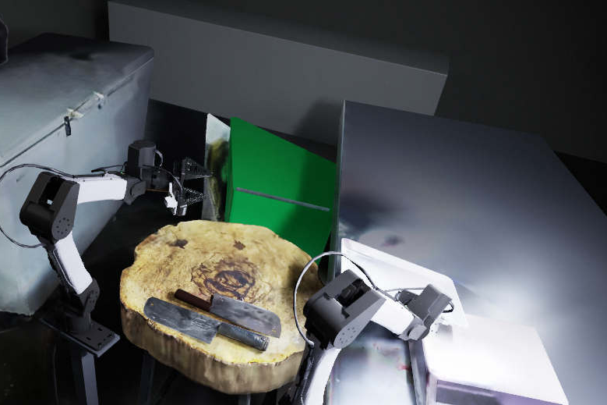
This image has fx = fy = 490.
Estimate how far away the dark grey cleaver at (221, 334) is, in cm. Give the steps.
Physical span ≈ 37.0 cm
Endpoints: (144, 307), (266, 350)
Apparent span = √((266 − 144)² + (350 − 307)²) = 129 px
Distance from the camera = focal length × physical span ÷ apparent span = 490 × 37.0 ÷ 129 = 140.5 cm
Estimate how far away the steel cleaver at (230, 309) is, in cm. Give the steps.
Physical span ≈ 32.1 cm
Endpoints: (175, 291), (281, 327)
Apparent span = √((281 − 175)² + (327 − 291)²) = 112 px
Distance from the camera = focal length × physical span ÷ apparent span = 490 × 32.1 ÷ 112 = 140.4 cm
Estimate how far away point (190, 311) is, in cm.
139.5
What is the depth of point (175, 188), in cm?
131.9
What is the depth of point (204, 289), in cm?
149.5
